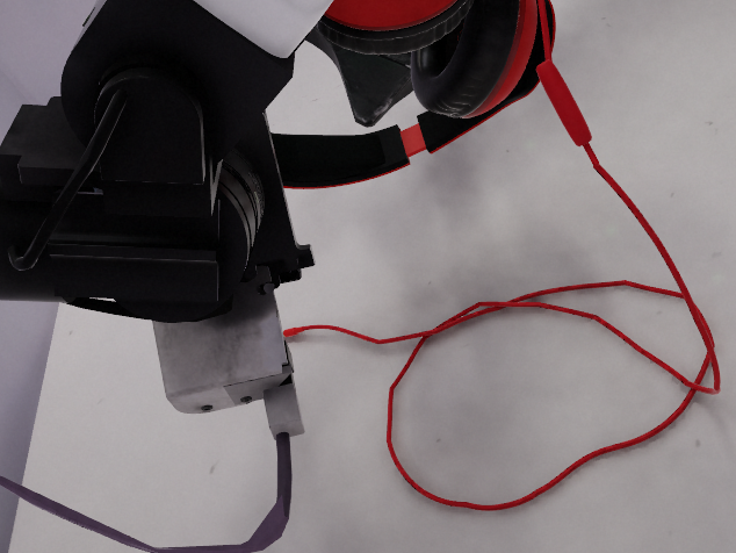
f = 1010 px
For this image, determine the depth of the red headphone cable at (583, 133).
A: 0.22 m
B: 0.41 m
B
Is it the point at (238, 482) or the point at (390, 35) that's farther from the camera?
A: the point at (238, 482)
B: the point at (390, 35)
A
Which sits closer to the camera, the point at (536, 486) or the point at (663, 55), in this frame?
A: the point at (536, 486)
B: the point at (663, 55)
A
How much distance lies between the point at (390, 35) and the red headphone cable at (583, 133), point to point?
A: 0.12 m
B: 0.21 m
A
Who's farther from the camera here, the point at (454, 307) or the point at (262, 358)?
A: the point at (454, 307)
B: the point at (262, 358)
A
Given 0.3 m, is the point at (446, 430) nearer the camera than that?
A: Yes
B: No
B
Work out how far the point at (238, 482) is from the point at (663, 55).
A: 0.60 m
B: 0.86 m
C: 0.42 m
C
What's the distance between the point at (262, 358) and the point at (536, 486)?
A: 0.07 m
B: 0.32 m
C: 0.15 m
C
